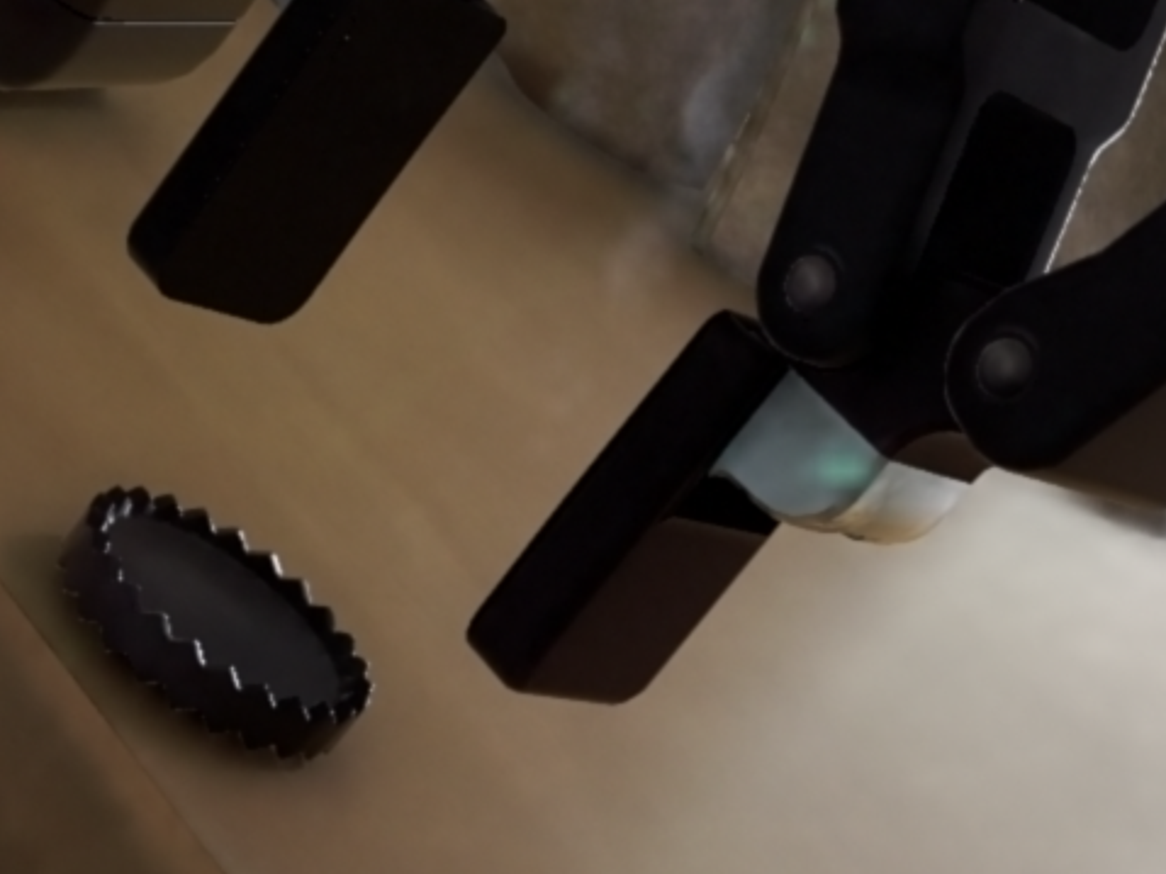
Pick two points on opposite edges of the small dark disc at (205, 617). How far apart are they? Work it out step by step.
Actual span ≈ 3.2 cm
Endpoints: (80, 518), (349, 730)
Span in pixels = √((349 − 80)² + (730 − 518)²) = 342 px
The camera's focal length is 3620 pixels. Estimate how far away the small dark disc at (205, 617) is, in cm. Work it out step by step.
Distance from the camera = focal length × actual span / span in pixels = 3620 × 3.2 / 342 = 33.9 cm
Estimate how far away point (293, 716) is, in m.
0.330
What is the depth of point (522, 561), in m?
0.309
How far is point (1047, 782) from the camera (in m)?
0.481
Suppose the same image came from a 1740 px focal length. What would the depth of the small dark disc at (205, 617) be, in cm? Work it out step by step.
Distance from the camera = focal length × actual span / span in pixels = 1740 × 3.2 / 342 = 16.3 cm
